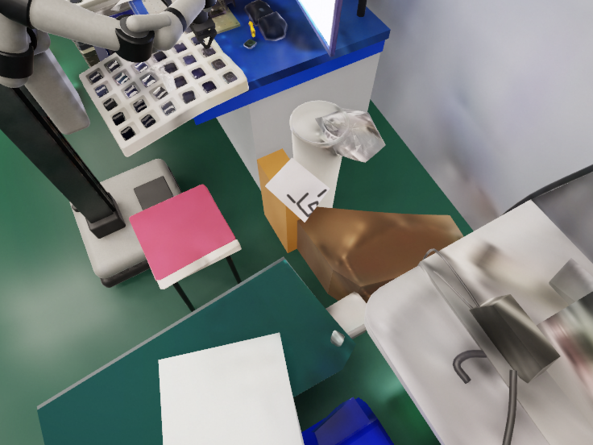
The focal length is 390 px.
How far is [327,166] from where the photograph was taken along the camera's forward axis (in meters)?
1.582

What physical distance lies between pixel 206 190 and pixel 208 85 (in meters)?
0.406

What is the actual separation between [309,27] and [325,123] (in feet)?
1.230

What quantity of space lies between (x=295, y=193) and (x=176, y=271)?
53.0cm

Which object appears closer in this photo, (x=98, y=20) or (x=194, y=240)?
(x=98, y=20)

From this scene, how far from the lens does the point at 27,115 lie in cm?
114.6

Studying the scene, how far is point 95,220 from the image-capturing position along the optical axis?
163.8 centimetres

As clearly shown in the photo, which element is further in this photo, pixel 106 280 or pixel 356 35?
pixel 106 280

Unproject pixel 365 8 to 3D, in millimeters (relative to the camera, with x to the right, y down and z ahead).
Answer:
(265, -822, 1511)

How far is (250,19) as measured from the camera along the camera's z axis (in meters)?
1.511

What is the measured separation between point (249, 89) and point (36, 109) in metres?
0.657

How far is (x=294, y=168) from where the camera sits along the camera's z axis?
1581mm

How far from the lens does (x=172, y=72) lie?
132.7cm

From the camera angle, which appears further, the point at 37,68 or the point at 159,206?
the point at 159,206

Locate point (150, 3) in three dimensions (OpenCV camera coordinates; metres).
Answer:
(-0.583, -0.873, 1.561)

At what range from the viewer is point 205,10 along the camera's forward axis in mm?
1095

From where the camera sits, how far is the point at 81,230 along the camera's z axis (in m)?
1.731

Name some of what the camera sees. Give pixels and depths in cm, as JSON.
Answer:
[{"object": "white sign sheet", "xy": [306, 187], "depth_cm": 153.8}, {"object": "clear plastic bag", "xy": [363, 138], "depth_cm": 146.4}, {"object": "crumpled translucent strip", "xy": [164, 76], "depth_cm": 131.4}, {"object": "pink stool", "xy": [184, 247], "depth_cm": 141.1}, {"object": "white tray", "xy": [227, 89], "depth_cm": 128.6}]
